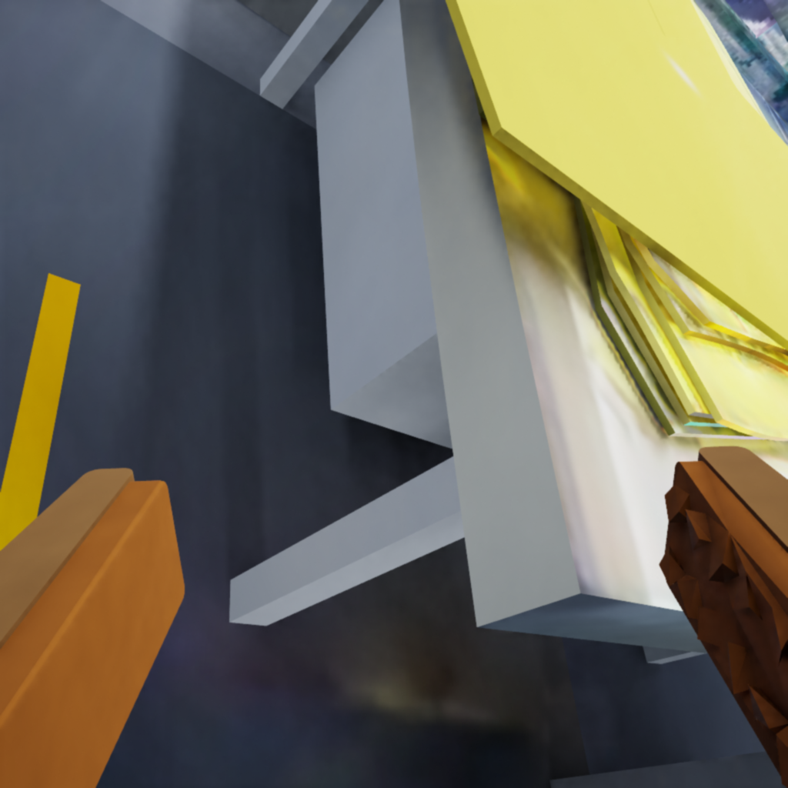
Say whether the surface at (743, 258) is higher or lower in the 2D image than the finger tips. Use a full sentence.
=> In the 2D image, the surface at (743, 258) appears higher than the finger tips.
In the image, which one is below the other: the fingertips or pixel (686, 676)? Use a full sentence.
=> Pixel (686, 676) appears below the fingertips in the image.
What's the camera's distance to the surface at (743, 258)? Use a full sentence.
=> Seen from the camera, the surface at (743, 258) lies at a depth of 358 millimeters.
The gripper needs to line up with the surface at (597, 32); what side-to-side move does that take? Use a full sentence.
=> Relative to the jaws, the side-to-side position of the surface at (597, 32) is 101 millimeters right.
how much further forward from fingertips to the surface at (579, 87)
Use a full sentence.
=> The gripper's remaining advance to be level with the surface at (579, 87) is 272 millimeters.
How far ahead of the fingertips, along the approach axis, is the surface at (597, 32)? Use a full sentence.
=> In the gripper's forward direction, the gap from the tips to the surface at (597, 32) measures 356 millimeters.
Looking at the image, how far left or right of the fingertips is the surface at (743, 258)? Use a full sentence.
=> To line the gripper up with the surface at (743, 258), it needs to move 171 millimeters right.
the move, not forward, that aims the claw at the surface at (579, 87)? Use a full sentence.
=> For a straight-on approach to the surface at (579, 87), shift the end effector 74 millimeters right and 51 millimeters up.
